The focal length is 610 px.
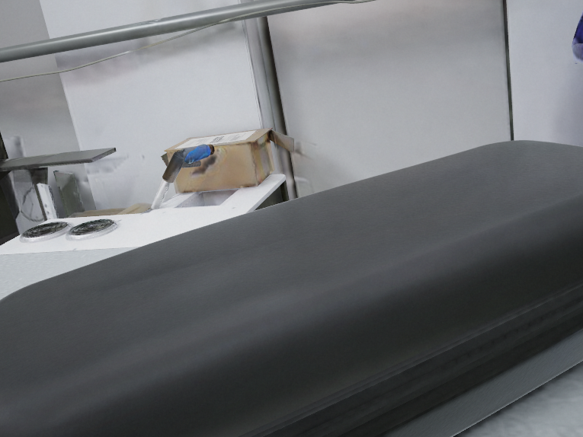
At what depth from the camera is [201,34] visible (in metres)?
1.749

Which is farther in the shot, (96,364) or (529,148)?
(529,148)

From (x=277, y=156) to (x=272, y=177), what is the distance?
19.8cm

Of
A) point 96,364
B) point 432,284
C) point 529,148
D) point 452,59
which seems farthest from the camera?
point 452,59

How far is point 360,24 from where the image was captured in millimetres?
1720

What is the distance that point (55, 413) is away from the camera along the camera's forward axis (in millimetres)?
116

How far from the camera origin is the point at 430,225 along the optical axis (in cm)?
17.4

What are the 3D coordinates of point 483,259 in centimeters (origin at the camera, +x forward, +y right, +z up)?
(15.7, 4.9, -1.1)

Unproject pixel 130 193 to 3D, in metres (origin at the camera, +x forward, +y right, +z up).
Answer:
(1.997, -0.524, 0.081)

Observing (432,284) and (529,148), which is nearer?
(432,284)

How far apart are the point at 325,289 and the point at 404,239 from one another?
0.034 metres

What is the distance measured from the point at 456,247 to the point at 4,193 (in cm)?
189.0

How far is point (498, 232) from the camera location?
0.164 m

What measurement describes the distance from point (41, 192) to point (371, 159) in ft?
3.152

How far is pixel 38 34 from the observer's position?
2011 mm

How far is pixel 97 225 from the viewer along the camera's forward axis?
4.916ft

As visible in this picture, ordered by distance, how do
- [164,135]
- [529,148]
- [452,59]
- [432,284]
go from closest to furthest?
[432,284], [529,148], [452,59], [164,135]

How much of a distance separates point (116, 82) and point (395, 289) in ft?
6.131

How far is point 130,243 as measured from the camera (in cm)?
135.8

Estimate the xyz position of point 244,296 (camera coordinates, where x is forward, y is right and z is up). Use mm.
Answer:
(149, -11, -19)

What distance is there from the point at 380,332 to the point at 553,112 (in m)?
1.587

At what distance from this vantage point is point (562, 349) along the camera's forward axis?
17.2 centimetres

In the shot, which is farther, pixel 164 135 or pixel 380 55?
pixel 164 135
